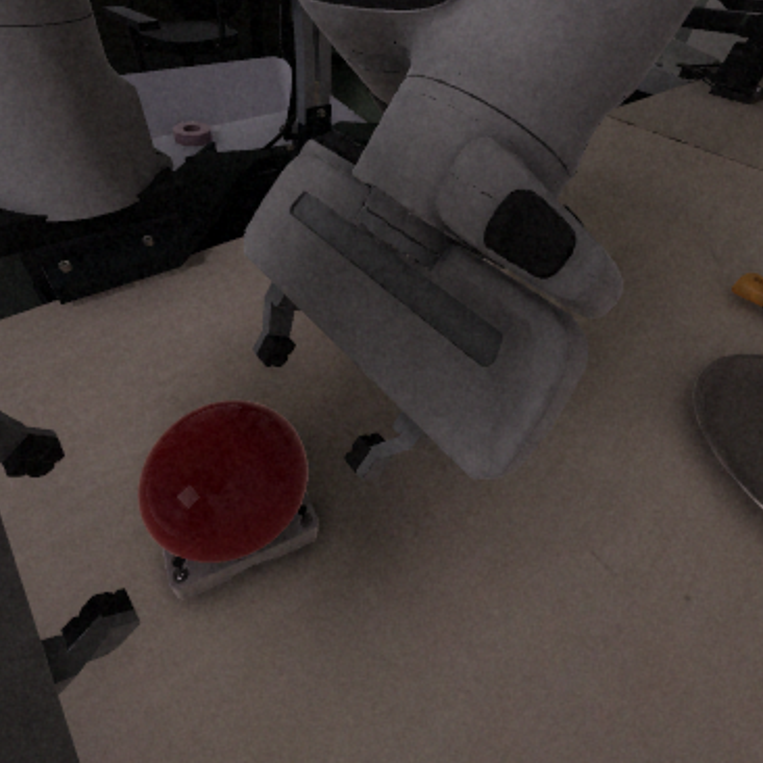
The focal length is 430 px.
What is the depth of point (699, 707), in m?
0.218
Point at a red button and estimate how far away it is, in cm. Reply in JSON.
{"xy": [219, 497], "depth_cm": 20.7}
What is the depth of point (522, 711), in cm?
21.1
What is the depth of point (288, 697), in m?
0.208
